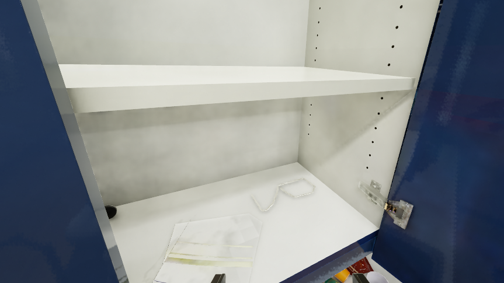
How far ahead of the fingertips, in the direction they point, is point column 499, row 244?
Approximately 147 millimetres
how much do we shift the wrist sideways to center the fingers on point column 499, row 244
Right 311 millimetres
Quick one: lateral offset from the jaws to point column 202, row 219?
Left 181 millimetres
What left/right and up/down correction puts point column 406, row 184 dead ahead of the jaws?
Right 231 millimetres, then up 39 millimetres
Is the gripper going to be short of point column 406, row 184 even after moving 100 millimetres in the direction it points? True or false?
True
